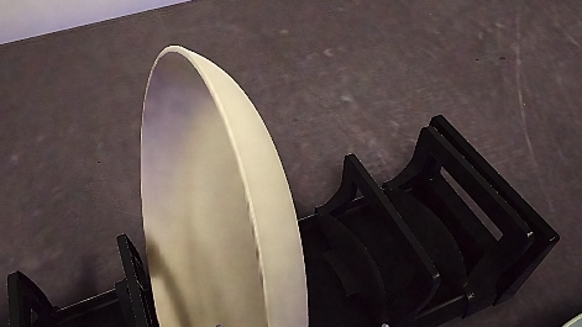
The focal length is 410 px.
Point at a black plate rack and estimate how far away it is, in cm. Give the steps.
Position in the image: (391, 274)
Endpoints: (369, 172), (437, 326)
Apparent size = √((437 - 369)² + (326 - 172)²) = 168 px
Real size ≈ 11.0 cm
Depth = focal length · real size / apparent size = 410 · 11.0 / 168 = 26.8 cm
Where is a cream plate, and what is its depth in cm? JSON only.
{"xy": [200, 241], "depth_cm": 25.3}
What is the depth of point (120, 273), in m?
0.314
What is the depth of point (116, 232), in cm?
33.7
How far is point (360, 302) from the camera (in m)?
0.282
